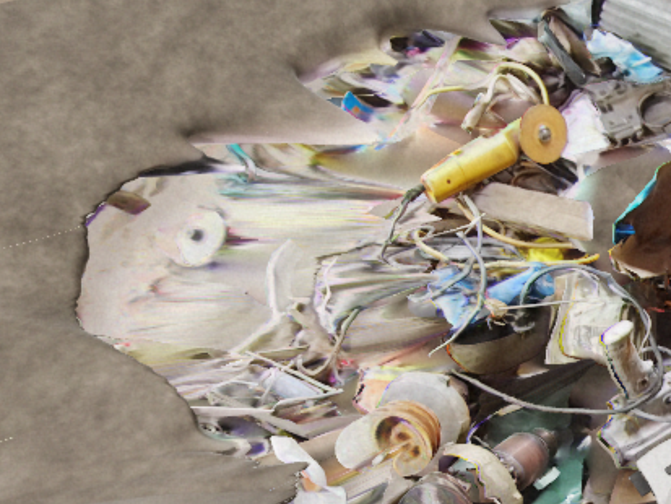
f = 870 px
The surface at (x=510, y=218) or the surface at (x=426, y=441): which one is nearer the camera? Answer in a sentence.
It looks like the surface at (x=426, y=441) is nearer.
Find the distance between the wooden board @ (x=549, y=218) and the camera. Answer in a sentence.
The depth is 1.47 metres.
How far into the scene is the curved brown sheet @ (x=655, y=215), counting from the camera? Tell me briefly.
Maybe 1.33 metres.
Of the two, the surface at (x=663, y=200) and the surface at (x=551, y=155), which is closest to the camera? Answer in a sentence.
The surface at (x=663, y=200) sits closer.
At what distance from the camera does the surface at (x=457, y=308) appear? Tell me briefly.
About 1.40 metres.
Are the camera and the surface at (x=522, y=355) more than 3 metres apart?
No
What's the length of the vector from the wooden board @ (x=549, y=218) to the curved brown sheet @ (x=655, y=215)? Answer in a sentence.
It comes to 0.19 metres.
